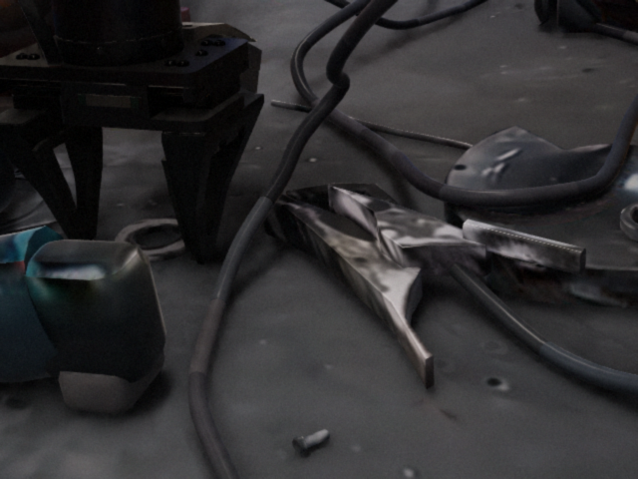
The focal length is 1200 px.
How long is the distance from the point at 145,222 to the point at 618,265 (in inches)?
9.42

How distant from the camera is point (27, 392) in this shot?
1.605 feet

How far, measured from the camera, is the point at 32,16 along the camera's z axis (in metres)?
0.489

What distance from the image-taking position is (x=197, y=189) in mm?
535

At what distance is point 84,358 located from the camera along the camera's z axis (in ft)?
1.503

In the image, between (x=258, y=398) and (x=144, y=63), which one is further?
(x=144, y=63)

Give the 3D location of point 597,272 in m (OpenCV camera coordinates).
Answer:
(0.117, 0.014, 0.505)

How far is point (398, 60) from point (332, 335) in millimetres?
347

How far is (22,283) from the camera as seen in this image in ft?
1.483

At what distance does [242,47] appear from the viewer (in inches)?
21.77

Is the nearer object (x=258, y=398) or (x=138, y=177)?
(x=258, y=398)

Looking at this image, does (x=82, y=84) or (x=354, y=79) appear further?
(x=354, y=79)

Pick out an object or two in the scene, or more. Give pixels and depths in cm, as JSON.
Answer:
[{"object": "thin dark grey rod", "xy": [443, 140], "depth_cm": 67.6}, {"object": "dark cable", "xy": [435, 17], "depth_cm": 86.1}, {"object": "grey cable", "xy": [618, 147], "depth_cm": 58.9}, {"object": "screw", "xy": [315, 439], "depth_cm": 44.0}]

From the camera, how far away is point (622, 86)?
73.9 centimetres

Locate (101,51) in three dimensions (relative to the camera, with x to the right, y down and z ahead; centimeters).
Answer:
(-9.4, -8.1, 52.2)

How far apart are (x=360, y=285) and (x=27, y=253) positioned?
0.143 m

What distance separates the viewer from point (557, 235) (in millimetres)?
532

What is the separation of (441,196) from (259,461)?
179 mm
